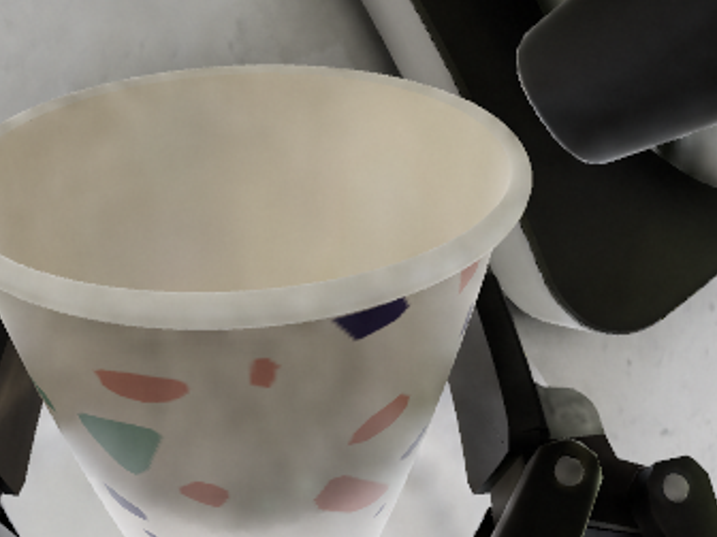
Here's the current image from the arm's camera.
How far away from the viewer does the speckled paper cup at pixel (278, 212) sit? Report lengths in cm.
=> 13.2 centimeters
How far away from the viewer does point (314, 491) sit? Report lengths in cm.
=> 7.5 centimeters
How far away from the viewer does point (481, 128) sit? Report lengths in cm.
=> 9.3 centimeters
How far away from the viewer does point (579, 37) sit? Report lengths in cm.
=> 6.8 centimeters
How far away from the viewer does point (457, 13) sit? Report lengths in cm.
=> 13.7 centimeters
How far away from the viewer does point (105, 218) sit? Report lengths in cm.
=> 11.2 centimeters
